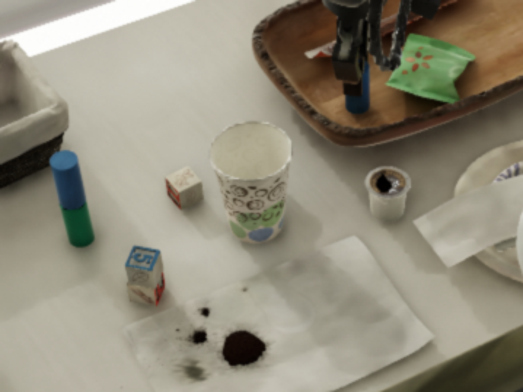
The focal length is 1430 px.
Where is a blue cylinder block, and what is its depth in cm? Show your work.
Location: (70, 194)
Endpoints: (61, 150), (74, 208)
Size in the image = sqrt((74 - 61)**2 + (208 - 150)**2) = 59 px
Real size ~ 6.4 cm
Distance from the camera = focal length * real size / size in the image = 1430 * 6.4 / 59 = 155.1 cm
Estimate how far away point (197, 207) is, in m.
1.60
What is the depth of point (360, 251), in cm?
154.7
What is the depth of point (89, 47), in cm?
177.3
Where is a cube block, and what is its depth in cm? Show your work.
Location: (140, 267)
Endpoints: (140, 287), (148, 247)
Size in the image = sqrt((148 - 140)**2 + (287 - 247)**2) = 41 px
Real size ~ 4.2 cm
Distance from the camera = focal length * real size / size in the image = 1430 * 4.2 / 41 = 146.5 cm
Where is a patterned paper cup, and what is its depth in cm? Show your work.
Location: (262, 181)
Endpoints: (250, 121), (250, 243)
Size in the image = 243 - 121 = 122 px
Real size ~ 13.4 cm
Distance from the camera = focal length * real size / size in the image = 1430 * 13.4 / 122 = 157.1 cm
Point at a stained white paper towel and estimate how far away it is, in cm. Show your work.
Location: (232, 375)
Endpoints: (156, 391), (391, 285)
Size in the image = sqrt((391 - 156)**2 + (391 - 285)**2) = 258 px
Real size ~ 27.3 cm
Distance from the camera = focal length * real size / size in the image = 1430 * 27.3 / 258 = 151.3 cm
